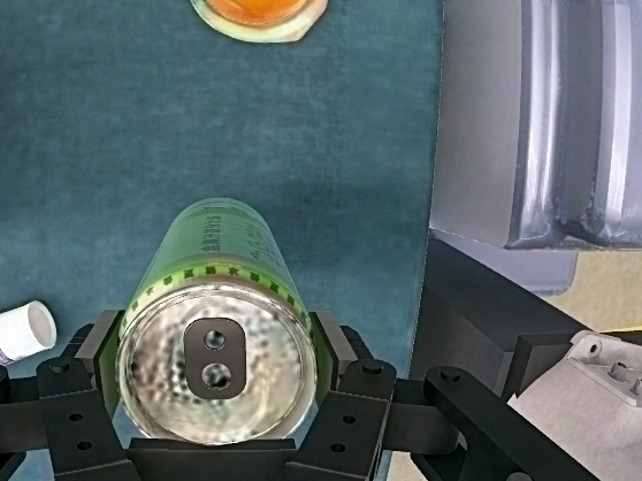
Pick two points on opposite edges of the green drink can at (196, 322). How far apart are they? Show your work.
True span ≈ 5.1 cm
Edges: (121, 322), (311, 322)
Span in the image = 311 - 121 = 190 px
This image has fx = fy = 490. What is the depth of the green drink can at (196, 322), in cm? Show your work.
Depth = focal length · true span / span in the image = 490 · 5.1 / 190 = 13.2 cm
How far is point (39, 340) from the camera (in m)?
0.287
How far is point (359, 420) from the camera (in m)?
0.082
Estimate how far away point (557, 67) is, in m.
0.341
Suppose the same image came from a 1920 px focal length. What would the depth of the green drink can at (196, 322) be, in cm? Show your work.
Depth = focal length · true span / span in the image = 1920 · 5.1 / 190 = 51.5 cm
